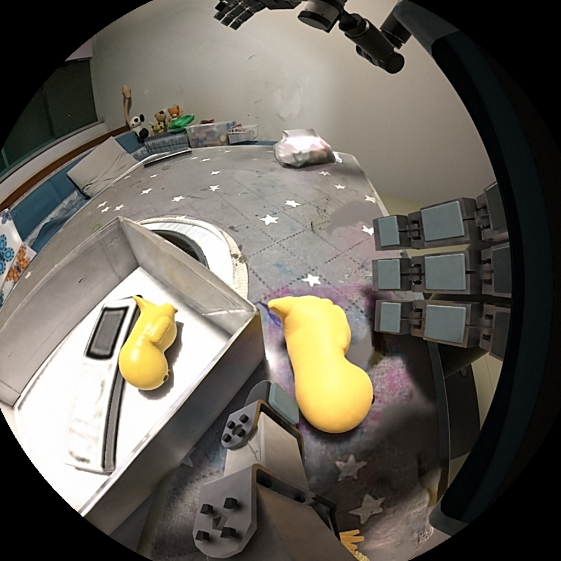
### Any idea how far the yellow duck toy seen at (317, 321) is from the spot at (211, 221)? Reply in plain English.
Somewhere around 22 centimeters.

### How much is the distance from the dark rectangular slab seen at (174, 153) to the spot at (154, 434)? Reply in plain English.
The distance is about 68 centimeters.

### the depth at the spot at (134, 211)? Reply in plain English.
Looks like 30 centimeters.

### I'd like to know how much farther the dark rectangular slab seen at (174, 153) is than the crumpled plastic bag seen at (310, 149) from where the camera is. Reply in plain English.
That's about 12 centimeters.

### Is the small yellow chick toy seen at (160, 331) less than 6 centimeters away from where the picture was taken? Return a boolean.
false

